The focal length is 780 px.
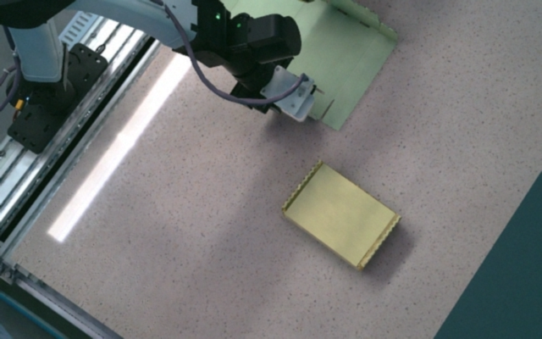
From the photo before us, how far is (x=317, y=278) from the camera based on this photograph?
3.966 ft

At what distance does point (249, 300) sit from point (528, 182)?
1.568 feet

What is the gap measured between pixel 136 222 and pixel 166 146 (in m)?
0.137

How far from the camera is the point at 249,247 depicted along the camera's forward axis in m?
1.232

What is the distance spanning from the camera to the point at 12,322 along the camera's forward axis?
43.27 inches

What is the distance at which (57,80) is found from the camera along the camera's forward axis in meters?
1.162

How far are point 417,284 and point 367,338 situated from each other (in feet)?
0.376

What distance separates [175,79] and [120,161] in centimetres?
17.0

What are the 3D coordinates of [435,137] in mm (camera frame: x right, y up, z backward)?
(268, 52, -1259)

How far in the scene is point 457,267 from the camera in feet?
3.924

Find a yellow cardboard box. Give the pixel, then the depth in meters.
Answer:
[362, 219], 1.188 meters

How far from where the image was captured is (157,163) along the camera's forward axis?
1286 mm

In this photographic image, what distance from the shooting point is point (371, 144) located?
49.81 inches

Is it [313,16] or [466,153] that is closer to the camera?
[466,153]

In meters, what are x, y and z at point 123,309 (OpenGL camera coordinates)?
(-0.232, -0.220, -1.220)

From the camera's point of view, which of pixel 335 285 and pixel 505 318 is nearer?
pixel 505 318

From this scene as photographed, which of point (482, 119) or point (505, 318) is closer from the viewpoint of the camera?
point (505, 318)

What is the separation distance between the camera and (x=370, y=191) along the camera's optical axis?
4.075 ft
